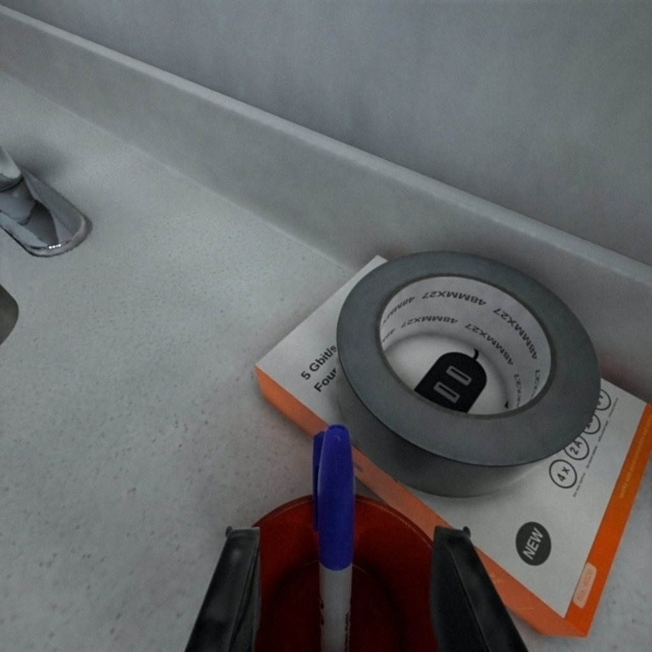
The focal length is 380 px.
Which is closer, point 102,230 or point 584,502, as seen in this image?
point 584,502

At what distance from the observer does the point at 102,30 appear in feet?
1.231

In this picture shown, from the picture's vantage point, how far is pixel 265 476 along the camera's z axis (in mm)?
229

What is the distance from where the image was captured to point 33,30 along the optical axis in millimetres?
440

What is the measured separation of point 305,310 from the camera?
1.006 feet

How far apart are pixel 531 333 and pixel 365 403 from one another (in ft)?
0.308

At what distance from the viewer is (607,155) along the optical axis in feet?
0.577

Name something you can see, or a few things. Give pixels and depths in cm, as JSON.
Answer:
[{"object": "marker", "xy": [337, 617], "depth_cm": 13.6}, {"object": "faucet", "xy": [46, 237], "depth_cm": 34.5}]

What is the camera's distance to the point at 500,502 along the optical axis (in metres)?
0.180

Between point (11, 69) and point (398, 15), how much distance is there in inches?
26.06

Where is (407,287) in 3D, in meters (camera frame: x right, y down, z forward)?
(0.042, -0.020, 0.195)

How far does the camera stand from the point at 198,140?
361 mm

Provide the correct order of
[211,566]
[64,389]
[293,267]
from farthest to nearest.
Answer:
[293,267] > [64,389] > [211,566]

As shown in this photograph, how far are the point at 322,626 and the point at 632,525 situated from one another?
0.611ft

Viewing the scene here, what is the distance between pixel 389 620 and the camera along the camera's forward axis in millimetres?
179

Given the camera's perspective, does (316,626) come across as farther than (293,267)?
No

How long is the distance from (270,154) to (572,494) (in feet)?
0.982

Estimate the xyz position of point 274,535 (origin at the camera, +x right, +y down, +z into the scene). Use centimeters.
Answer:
(-2.0, 8.1, 14.8)
